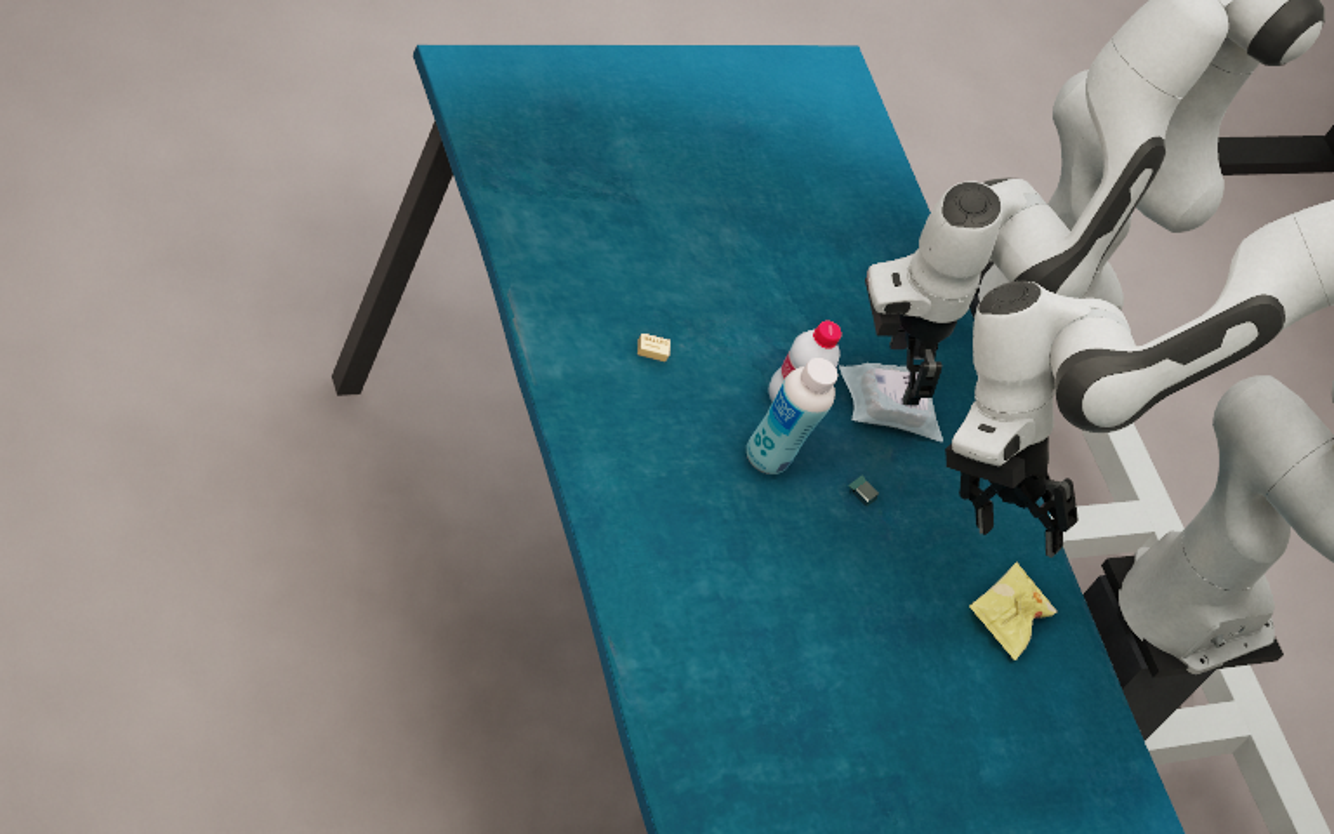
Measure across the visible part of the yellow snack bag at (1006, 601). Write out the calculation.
Physical size ≈ 7.0 cm
Endpoints: (993, 587), (1031, 628)
Size in the image = √((1031 - 993)² + (628 - 587)²) = 56 px
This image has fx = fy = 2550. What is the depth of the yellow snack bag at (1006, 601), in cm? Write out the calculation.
Distance = focal length · physical size / size in the image = 2550 · 7.0 / 56 = 318.8 cm
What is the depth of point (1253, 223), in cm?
499.9
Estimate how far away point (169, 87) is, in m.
4.243
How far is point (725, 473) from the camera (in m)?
3.209
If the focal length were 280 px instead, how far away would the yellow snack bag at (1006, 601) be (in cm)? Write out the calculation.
Distance = focal length · physical size / size in the image = 280 · 7.0 / 56 = 35.0 cm
